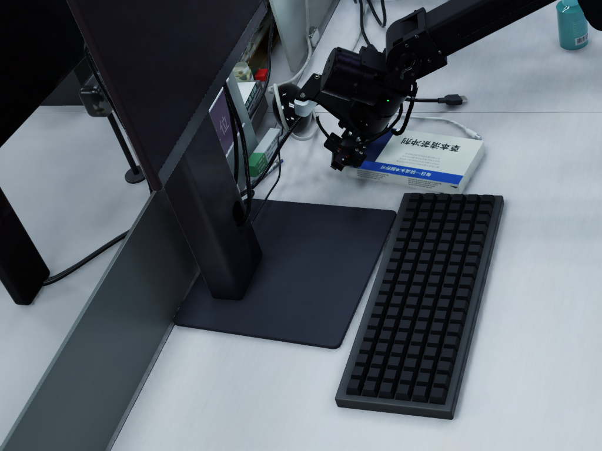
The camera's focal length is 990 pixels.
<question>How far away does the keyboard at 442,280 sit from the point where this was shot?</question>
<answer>That's 4.1 ft.</answer>
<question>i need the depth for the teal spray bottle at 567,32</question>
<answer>I'd say 5.1 ft.</answer>
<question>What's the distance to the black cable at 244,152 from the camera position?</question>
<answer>4.3 ft or so.</answer>
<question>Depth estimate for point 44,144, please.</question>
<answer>Approximately 5.7 ft.</answer>
